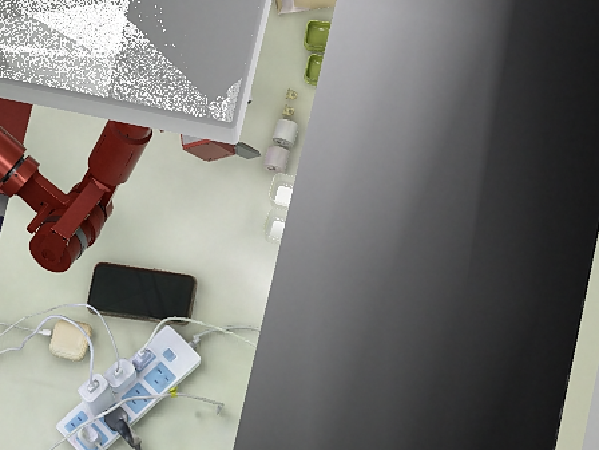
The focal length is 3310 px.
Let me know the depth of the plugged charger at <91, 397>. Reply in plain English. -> About 4.48 meters.
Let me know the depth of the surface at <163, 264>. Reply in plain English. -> About 4.62 meters.
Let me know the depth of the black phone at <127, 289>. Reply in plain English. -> About 4.60 meters.
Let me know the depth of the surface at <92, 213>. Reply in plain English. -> About 4.35 meters.
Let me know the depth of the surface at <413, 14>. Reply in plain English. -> About 2.53 meters.
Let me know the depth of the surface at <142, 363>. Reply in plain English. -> About 4.53 meters.
